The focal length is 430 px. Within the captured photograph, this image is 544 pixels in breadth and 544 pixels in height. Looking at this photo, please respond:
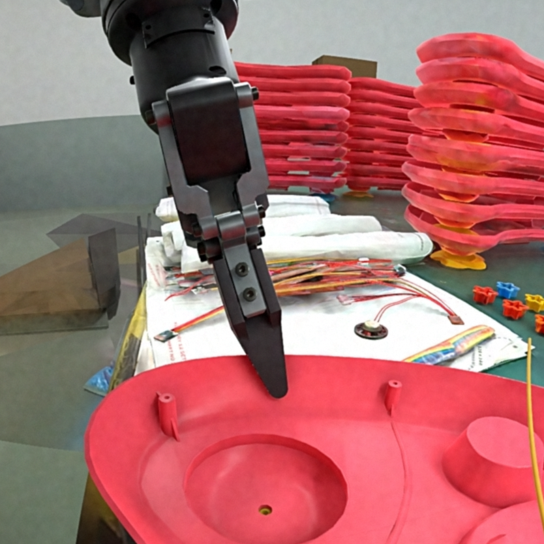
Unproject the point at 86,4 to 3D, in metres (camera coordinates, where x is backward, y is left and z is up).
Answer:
(-0.196, 0.111, 0.150)

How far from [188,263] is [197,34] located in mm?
247

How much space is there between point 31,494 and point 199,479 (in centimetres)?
109.8

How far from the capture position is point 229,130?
0.488 ft

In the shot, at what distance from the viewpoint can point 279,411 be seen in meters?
0.170

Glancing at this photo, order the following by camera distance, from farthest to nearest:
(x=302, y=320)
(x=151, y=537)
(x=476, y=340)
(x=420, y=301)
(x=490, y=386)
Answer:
(x=420, y=301) > (x=302, y=320) > (x=476, y=340) > (x=490, y=386) > (x=151, y=537)

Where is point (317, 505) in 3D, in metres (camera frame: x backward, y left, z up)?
(-0.138, -0.014, -0.084)

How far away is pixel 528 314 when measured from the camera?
1.189ft

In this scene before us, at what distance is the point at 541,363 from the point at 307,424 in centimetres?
22.0

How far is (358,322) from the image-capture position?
13.53 inches

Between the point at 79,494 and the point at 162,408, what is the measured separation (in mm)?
1051

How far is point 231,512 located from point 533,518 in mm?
105

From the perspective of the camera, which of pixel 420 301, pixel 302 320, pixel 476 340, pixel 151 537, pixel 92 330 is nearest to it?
pixel 151 537

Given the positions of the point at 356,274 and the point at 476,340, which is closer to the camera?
the point at 476,340

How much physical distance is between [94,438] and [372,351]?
8.66 inches

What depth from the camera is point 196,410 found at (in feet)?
0.529

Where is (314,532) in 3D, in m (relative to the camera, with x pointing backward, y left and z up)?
(-0.125, -0.012, -0.088)

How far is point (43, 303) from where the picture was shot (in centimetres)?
183.6

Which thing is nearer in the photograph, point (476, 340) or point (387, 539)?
point (387, 539)

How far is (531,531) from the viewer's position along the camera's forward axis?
102 millimetres

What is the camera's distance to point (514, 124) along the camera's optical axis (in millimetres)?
442

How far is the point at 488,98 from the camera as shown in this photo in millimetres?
406

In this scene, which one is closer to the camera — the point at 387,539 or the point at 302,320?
the point at 387,539
